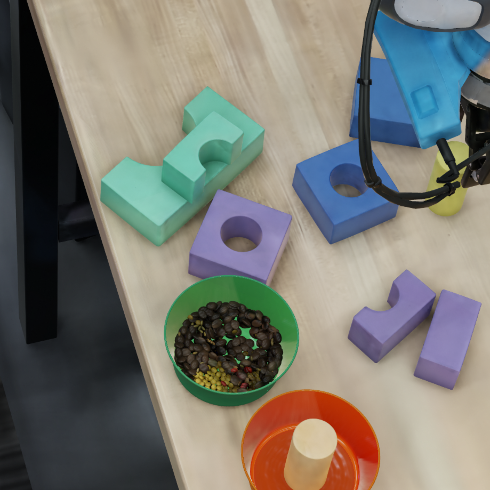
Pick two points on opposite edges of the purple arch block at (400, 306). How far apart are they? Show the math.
Physical size ≈ 8.6 cm
Edge pixels: (357, 347), (425, 284)
Size in the image = √((425 - 357)² + (347 - 284)²) = 93 px
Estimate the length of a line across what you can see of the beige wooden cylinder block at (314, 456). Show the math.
Physical size ≈ 3.7 cm
Edge pixels: (289, 449), (331, 461)
Size in the image = √((331 - 289)² + (461 - 449)²) = 44 px
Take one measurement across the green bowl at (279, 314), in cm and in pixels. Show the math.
Physical size ≈ 12.0 cm
Edge pixels: (182, 384), (275, 291)
Size in the image = √((275 - 182)² + (384 - 291)²) = 132 px
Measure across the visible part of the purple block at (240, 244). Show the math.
Physical size ≈ 8.1 cm
Edge pixels: (199, 229), (280, 259)
Size in the image = √((280 - 199)² + (259 - 229)²) = 86 px
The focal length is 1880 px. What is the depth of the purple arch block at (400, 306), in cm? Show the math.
Depth = focal length × physical size / size in the image = 1880 × 8.6 / 93 = 173.8 cm
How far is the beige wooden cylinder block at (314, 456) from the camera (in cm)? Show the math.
Depth = focal length × physical size / size in the image = 1880 × 3.7 / 44 = 158.1 cm
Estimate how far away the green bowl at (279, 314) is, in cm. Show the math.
Depth = focal length × physical size / size in the image = 1880 × 12.0 / 132 = 170.9 cm
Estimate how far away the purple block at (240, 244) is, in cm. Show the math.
Depth = focal length × physical size / size in the image = 1880 × 8.1 / 86 = 177.1 cm
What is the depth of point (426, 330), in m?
1.752
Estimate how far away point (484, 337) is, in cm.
175.4
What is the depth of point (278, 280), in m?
1.765
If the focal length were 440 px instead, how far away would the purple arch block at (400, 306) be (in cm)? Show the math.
Depth = focal length × physical size / size in the image = 440 × 8.6 / 93 = 40.7 cm
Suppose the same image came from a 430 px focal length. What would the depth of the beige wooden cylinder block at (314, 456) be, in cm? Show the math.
Depth = focal length × physical size / size in the image = 430 × 3.7 / 44 = 36.2 cm
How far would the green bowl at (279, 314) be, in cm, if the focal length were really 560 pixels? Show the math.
Depth = focal length × physical size / size in the image = 560 × 12.0 / 132 = 50.9 cm
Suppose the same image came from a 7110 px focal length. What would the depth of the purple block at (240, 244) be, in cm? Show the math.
Depth = focal length × physical size / size in the image = 7110 × 8.1 / 86 = 669.7 cm
